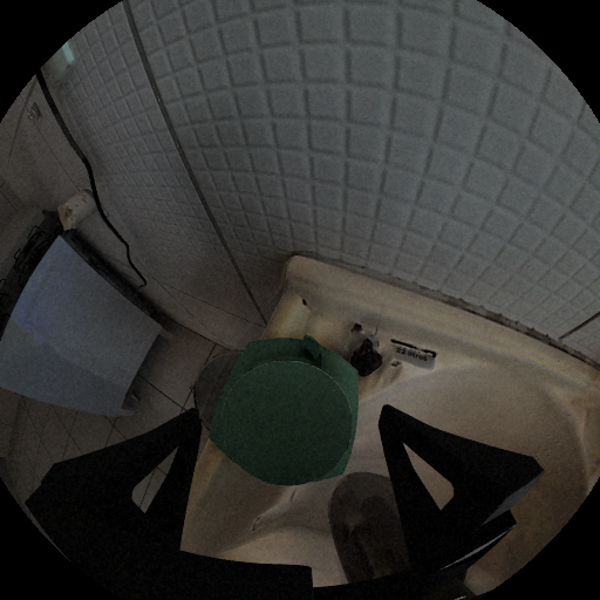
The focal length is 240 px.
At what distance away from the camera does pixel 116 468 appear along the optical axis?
40 mm

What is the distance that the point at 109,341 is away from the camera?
76.0 centimetres

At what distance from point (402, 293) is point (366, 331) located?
47mm

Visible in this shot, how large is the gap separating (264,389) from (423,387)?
18.6 centimetres

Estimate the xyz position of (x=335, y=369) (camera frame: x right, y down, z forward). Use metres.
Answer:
(0.027, 0.053, 0.175)

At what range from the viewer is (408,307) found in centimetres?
17.0

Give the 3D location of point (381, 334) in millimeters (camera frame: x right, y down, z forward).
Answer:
(69, 29, 193)

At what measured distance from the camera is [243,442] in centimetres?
7.3

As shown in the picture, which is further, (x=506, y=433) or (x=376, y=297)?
(x=506, y=433)

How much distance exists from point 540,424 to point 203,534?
1.283 ft

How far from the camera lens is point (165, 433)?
0.226 feet

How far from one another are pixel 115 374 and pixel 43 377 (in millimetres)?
367

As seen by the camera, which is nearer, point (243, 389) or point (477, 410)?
point (243, 389)

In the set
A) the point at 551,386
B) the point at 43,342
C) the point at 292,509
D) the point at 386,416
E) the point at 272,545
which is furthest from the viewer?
the point at 43,342

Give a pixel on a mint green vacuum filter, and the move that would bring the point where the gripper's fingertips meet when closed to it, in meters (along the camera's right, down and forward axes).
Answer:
(314, 415), offset (0.010, -0.017, -0.025)

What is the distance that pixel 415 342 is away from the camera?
0.184m

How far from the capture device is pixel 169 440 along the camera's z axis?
70mm

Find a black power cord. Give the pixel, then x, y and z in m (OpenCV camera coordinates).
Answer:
(96, 197), at (-0.264, -0.133, 0.212)

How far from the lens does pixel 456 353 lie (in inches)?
6.81
